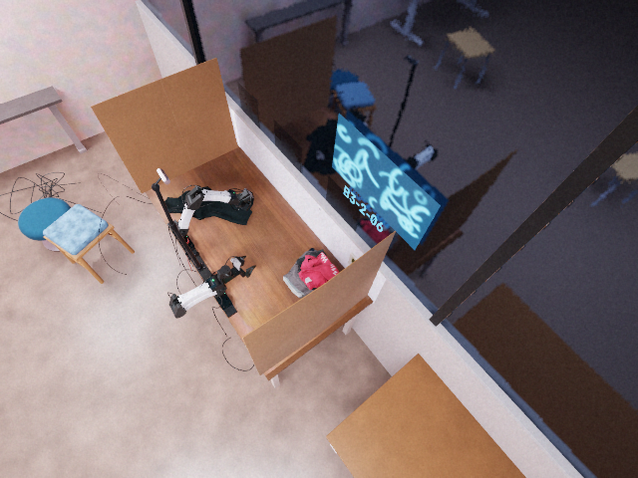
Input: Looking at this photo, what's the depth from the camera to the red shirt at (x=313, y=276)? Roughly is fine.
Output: 2.3 metres
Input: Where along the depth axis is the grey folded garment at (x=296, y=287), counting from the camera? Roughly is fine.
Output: 2.3 metres
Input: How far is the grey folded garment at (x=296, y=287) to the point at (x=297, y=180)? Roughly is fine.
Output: 0.7 metres
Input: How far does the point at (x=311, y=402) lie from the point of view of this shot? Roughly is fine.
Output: 2.7 metres
